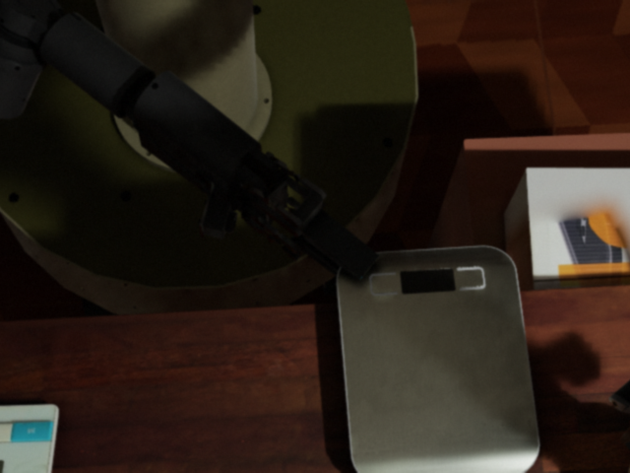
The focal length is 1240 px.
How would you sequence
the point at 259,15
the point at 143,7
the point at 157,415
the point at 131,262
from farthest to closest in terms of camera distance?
the point at 259,15 > the point at 131,262 > the point at 143,7 > the point at 157,415

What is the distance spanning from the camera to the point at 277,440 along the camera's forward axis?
0.93 metres

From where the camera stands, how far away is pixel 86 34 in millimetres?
979

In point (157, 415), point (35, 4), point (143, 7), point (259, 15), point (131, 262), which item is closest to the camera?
point (157, 415)

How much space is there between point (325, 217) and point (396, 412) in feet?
0.51

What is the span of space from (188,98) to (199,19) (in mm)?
238

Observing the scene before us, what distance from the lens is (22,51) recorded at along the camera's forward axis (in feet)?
3.27

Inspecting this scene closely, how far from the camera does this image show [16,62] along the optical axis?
3.283ft

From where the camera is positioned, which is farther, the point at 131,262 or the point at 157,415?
the point at 131,262

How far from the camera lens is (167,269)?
1.42 metres

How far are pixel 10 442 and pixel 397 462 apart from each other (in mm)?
280

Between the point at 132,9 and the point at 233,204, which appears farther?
the point at 132,9

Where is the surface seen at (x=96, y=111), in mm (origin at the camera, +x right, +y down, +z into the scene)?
(-261, -149, 1483)

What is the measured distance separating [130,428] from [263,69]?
667 mm

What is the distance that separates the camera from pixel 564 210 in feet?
3.38

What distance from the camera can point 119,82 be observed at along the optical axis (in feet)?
3.17

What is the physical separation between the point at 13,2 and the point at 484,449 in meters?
0.51

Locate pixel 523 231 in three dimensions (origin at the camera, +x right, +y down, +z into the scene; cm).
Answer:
(17.8, -0.5, 105.3)

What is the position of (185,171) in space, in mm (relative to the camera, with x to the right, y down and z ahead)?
(-103, -51, 985)

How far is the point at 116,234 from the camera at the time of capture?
1434 millimetres

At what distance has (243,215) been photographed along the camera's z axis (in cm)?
97.6

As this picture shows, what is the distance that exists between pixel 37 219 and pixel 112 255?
99 mm

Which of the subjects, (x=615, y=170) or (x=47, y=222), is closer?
(x=615, y=170)
